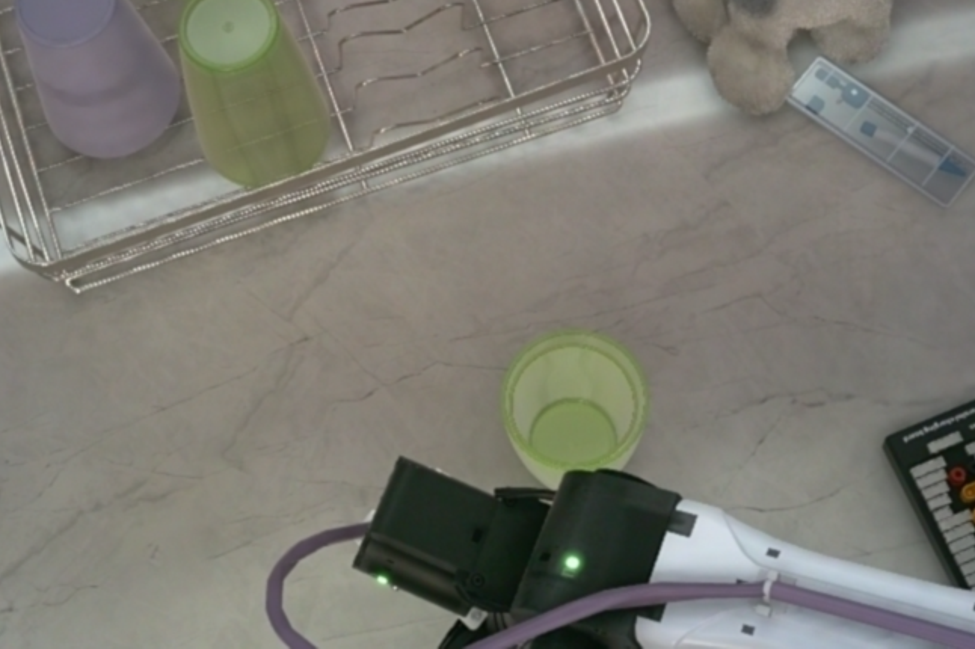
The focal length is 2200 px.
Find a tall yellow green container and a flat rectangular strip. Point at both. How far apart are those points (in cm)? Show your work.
Tall yellow green container: at (245, 142), depth ≈ 131.4 cm
Flat rectangular strip: at (870, 129), depth ≈ 138.7 cm
Gap across the image ≈ 38.6 cm
Depth gap = 138.7 − 131.4 = 7.3 cm
Distance = √(gap across the image² + depth gap²) = √(38.6² + 7.3²) = 39.3 cm
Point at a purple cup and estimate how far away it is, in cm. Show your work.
Position in the image: (74, 49)
Opposite edges: (33, 75), (153, 35)
Apparent span = √((153 − 33)² + (75 − 35)²) = 126 px
True span ≈ 7.7 cm
Depth = focal length × true span / apparent span = 2200 × 7.7 / 126 = 134.4 cm
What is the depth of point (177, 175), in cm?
140.7
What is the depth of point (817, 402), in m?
1.33
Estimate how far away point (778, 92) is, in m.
1.38
